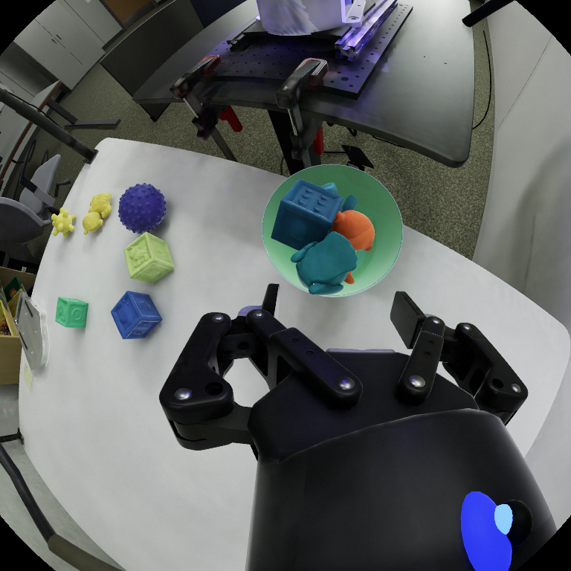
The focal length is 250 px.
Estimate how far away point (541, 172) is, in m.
0.435
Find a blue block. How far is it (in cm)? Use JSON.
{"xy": [307, 223], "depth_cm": 24.3}
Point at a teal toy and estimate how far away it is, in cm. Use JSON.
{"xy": [329, 259], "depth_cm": 22.4}
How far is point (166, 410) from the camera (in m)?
0.065
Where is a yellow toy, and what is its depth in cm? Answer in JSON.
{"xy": [90, 224], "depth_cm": 40.7}
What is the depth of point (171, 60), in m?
0.356
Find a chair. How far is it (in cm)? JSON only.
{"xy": [24, 215], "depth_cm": 81.8}
